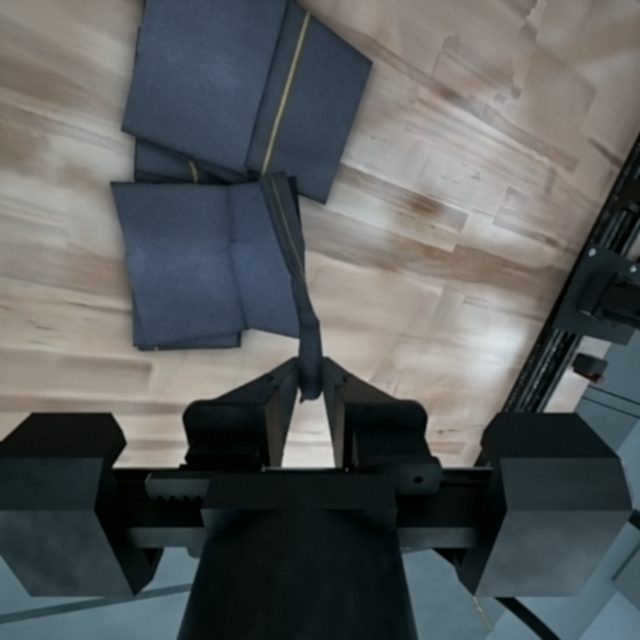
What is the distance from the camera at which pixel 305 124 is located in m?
0.28

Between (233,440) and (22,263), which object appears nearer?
(233,440)

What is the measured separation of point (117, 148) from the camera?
25.7 centimetres

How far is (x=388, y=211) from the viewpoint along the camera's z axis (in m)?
0.35

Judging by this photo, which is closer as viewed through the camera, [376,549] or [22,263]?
[376,549]

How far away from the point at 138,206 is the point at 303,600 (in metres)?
0.28

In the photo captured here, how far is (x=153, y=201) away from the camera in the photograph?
263 mm

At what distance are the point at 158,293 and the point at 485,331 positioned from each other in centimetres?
41.1

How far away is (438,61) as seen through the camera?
31.8 centimetres

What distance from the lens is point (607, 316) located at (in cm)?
45.9

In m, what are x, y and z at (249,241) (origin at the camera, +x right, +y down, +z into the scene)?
(-0.057, -0.064, 0.277)

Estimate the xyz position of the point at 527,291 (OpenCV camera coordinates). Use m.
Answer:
(0.288, -0.040, 0.474)

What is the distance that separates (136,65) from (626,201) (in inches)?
22.08

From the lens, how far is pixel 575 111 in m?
0.39

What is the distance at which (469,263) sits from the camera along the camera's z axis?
0.42m

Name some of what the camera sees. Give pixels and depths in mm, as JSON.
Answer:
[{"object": "denim trousers", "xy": [303, 90], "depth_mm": 273}]

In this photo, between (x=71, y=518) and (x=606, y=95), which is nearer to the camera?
(x=71, y=518)

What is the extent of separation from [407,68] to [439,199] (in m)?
0.13
